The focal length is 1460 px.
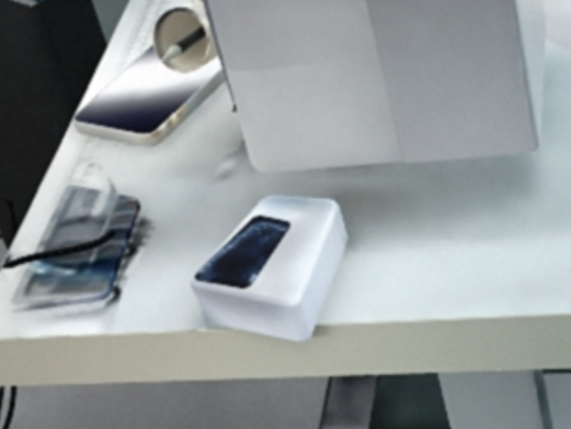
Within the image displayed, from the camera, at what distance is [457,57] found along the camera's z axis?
780mm

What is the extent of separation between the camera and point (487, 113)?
799mm

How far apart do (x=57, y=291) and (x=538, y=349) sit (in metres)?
0.272

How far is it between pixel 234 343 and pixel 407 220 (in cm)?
12.1

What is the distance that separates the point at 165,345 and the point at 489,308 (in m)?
0.176

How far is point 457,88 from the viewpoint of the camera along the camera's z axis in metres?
0.792

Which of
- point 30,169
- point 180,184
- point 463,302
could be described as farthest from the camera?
point 30,169

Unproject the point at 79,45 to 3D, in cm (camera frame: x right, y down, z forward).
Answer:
(-20.6, -16.9, 145.0)

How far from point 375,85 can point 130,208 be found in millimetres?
180

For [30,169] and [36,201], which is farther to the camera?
[30,169]

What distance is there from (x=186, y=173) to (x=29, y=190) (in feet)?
2.016

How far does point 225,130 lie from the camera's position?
947 mm

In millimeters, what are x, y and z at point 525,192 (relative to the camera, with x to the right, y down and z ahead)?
(131, -13, 826)

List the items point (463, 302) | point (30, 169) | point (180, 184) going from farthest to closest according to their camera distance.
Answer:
point (30, 169), point (180, 184), point (463, 302)

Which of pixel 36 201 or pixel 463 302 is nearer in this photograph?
pixel 463 302

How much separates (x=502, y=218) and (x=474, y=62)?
89 millimetres

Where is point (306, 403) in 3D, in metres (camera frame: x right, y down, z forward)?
(0.019, 0.183, 1.429)

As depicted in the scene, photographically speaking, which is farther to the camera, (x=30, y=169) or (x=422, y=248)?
(x=30, y=169)

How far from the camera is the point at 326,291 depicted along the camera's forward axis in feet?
2.585

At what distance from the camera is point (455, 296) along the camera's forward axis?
2.521ft

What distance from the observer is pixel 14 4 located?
4.441 feet

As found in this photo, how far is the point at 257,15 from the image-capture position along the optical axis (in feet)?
2.577

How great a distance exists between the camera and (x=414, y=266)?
0.795 metres
